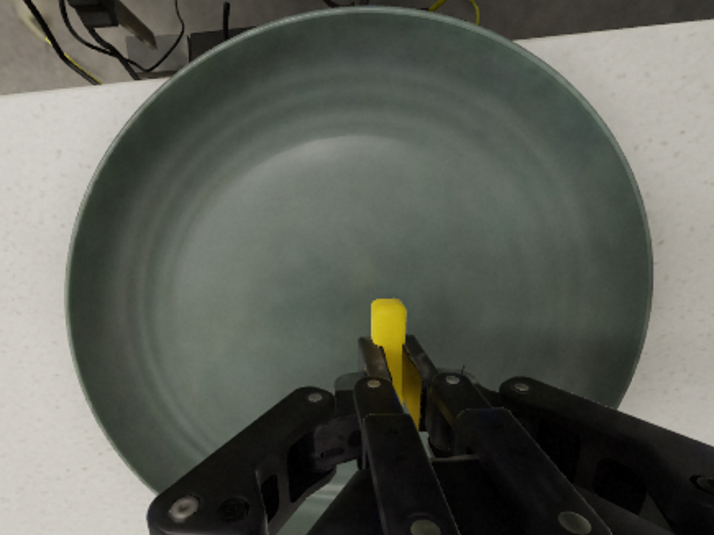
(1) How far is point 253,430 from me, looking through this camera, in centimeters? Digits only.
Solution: 9.9
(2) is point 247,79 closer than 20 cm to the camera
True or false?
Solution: true
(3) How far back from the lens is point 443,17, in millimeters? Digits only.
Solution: 157
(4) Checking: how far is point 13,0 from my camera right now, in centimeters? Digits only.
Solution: 88.7
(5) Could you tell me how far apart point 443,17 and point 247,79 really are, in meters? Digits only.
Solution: 0.074
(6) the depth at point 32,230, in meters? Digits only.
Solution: 0.187
